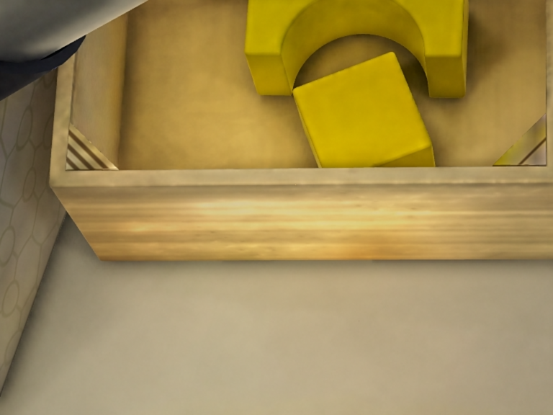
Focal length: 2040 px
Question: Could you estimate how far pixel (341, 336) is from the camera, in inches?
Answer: Approx. 22.3 inches.

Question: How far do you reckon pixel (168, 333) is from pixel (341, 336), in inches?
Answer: Approx. 1.9 inches.

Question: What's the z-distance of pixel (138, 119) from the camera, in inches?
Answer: Approx. 23.4 inches.

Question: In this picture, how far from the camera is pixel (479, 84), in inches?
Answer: Approx. 23.0 inches.

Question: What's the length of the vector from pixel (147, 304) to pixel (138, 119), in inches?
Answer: Approx. 2.2 inches.

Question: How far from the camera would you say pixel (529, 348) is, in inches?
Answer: Approx. 22.0 inches.

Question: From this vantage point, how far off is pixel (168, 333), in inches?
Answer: Approx. 22.6 inches.

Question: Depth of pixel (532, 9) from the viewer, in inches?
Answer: Approx. 23.2 inches.

